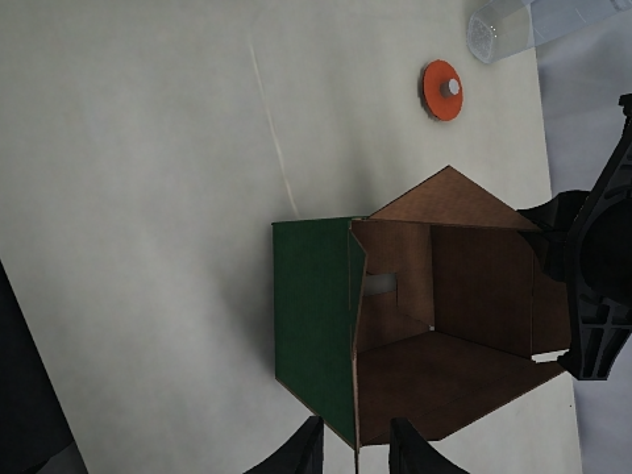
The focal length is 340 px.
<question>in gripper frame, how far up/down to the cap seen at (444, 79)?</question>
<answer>The up/down offset of the cap seen at (444, 79) from the tool axis, in the end effector's frame, is 11.0 inches up.</answer>
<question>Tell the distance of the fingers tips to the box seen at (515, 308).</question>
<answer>The box seen at (515, 308) is 9.8 inches away.</answer>
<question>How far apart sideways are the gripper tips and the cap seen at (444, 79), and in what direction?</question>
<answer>Probably 4.3 inches right.</answer>
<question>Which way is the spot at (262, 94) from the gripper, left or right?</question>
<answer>Left, as far as I can tell.</answer>
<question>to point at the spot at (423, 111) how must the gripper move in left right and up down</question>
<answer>3.3 inches right and 9.4 inches up, then it's aligned.</answer>
